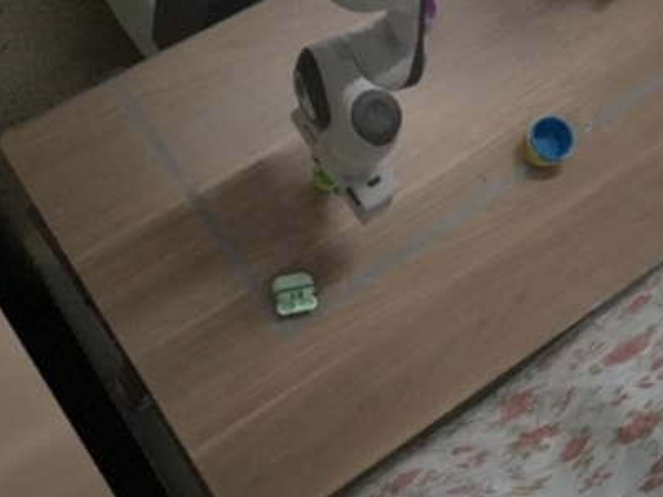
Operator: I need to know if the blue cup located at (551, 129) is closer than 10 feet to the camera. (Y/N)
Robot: Y
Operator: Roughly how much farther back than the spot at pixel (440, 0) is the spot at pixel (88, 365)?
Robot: About 2.2 feet
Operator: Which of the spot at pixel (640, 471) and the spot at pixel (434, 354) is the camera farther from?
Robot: The spot at pixel (434, 354)
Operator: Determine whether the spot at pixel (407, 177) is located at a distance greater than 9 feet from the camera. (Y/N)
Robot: N
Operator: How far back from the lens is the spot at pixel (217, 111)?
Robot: About 5.1 feet
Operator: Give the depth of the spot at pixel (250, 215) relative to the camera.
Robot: About 5.1 feet
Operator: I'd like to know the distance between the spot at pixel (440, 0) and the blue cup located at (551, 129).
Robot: About 0.9 feet
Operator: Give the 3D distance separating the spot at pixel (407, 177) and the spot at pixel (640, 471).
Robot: About 2.3 feet
